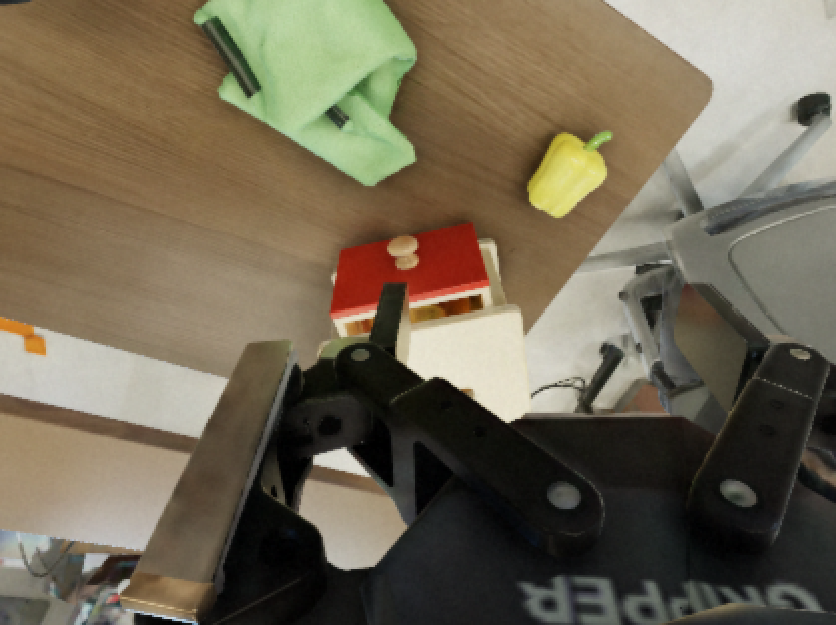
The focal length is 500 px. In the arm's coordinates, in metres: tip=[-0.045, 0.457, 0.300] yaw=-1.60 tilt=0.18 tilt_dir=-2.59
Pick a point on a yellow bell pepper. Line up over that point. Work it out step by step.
Yellow bell pepper: at (578, 161)
Going straight down, the gripper lands at: (457, 97)
Gap right in the picture ≈ 0.084 m
Gap up in the picture ≈ -0.036 m
Picture right, in the arm's axes = (cos(yaw), sin(yaw)) = (cos(-1.60), sin(-1.60)) = (-0.029, -1.000)
Picture up, in the arm's axes = (-sin(yaw), cos(yaw)) = (1.000, -0.029)
Move = gap right · picture right + gap up · picture up = 0.084 · (-0.029, -1.000) + (-0.036) · (1.000, -0.029) = (-0.038, -0.083) m
Goal = tip + move = (-0.045, 0.457) + (-0.038, -0.083) = (-0.083, 0.374) m
Length of the move = √((-0.038)² + (-0.083)²) = 0.091 m
Lined up already (within 0.02 m)? 0.091 ≥ 0.02, so no
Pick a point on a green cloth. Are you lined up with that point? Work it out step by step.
Green cloth: at (269, 33)
Going straight down, the gripper lands at: (457, 97)
Gap right in the picture ≈ -0.121 m
Gap up in the picture ≈ 0.047 m
Picture right, in the arm's axes = (cos(yaw), sin(yaw)) = (cos(-1.60), sin(-1.60)) = (-0.029, -1.000)
Picture up, in the arm's axes = (-sin(yaw), cos(yaw)) = (1.000, -0.029)
Move = gap right · picture right + gap up · picture up = -0.121 · (-0.029, -1.000) + 0.047 · (1.000, -0.029) = (0.051, 0.120) m
Goal = tip + move = (-0.045, 0.457) + (0.051, 0.120) = (0.006, 0.577) m
Length of the move = √(0.051² + 0.120²) = 0.130 m
Lined up (within 0.02 m)? 0.130 ≥ 0.02, so no
